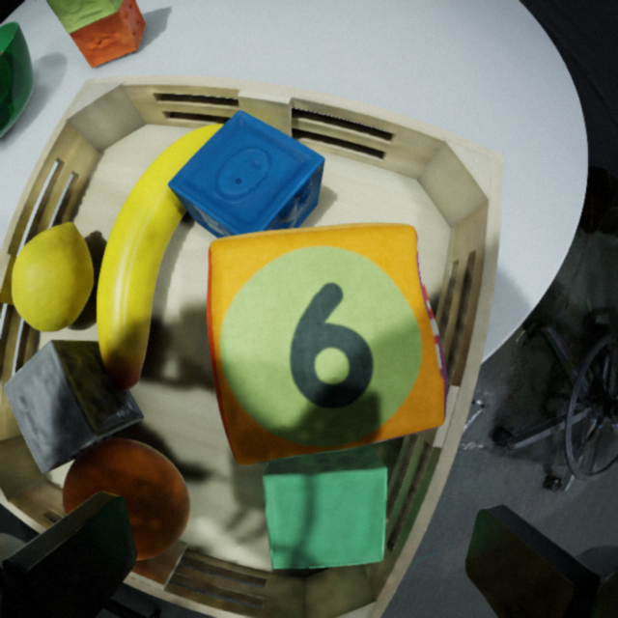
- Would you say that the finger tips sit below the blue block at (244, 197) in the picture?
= Yes
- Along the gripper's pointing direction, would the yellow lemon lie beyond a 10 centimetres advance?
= No
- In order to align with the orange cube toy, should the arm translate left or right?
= right
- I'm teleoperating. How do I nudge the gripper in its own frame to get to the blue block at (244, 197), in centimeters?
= left: 2.7; up: 11.4; forward: 5.6
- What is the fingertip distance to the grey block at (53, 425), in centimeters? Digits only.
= 13.8
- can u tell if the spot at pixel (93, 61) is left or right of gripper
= left
